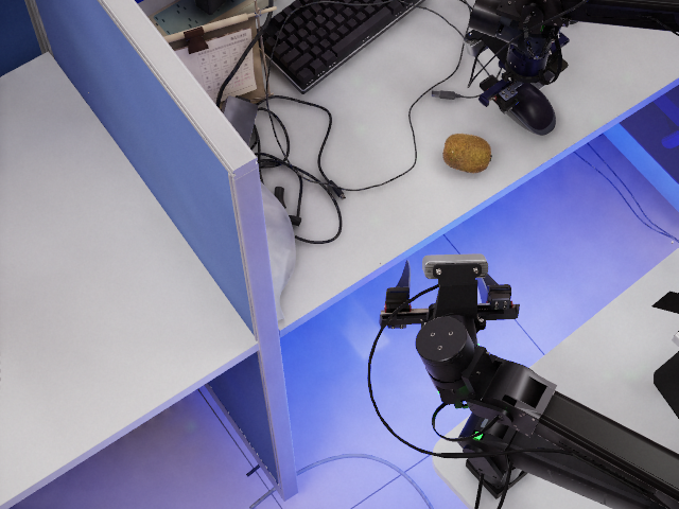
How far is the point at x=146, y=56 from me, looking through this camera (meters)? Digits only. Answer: 1.55
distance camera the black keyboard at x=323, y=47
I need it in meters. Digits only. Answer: 2.08
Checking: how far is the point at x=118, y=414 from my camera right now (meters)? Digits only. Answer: 1.84
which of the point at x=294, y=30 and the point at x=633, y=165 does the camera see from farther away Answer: point at x=633, y=165
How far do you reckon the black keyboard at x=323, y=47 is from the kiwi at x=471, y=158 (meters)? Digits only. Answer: 0.30
